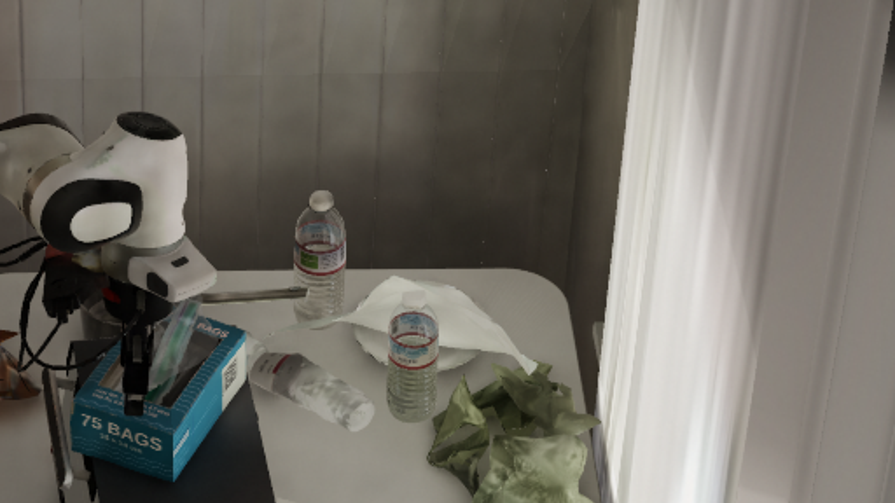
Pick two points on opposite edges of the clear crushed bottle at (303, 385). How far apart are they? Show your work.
Real size ≈ 5.4 cm
Opposite edges: (295, 403), (314, 365)
Apparent size = √((314 - 295)² + (403 - 365)²) = 42 px
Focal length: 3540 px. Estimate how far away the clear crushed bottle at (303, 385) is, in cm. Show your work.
Depth = focal length · real size / apparent size = 3540 · 5.4 / 42 = 455.1 cm
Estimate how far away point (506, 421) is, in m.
4.35
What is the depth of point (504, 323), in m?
4.54
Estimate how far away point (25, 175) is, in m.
3.72
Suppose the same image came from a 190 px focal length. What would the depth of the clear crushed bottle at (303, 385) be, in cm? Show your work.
Depth = focal length · real size / apparent size = 190 · 5.4 / 42 = 24.4 cm
